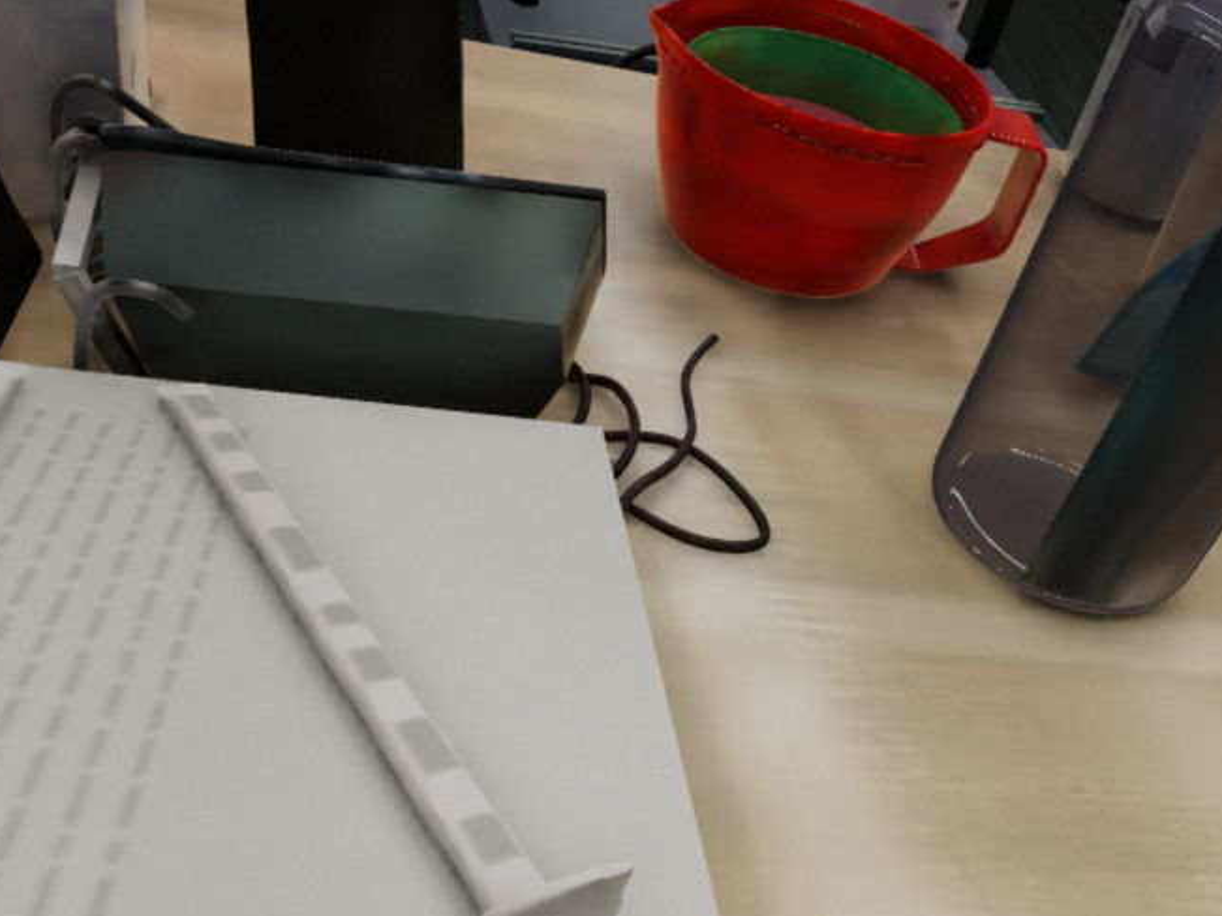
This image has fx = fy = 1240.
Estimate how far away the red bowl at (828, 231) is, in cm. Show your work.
Physical span ~ 15.7 cm
Edges: (656, 148), (1045, 148)
Span in the image = 1045 - 656 = 389 px
Depth = focal length * physical span / span in the image = 1240 * 15.7 / 389 = 50.0 cm
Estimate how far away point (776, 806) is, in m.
0.318
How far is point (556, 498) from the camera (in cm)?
31.8
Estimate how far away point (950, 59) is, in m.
0.527
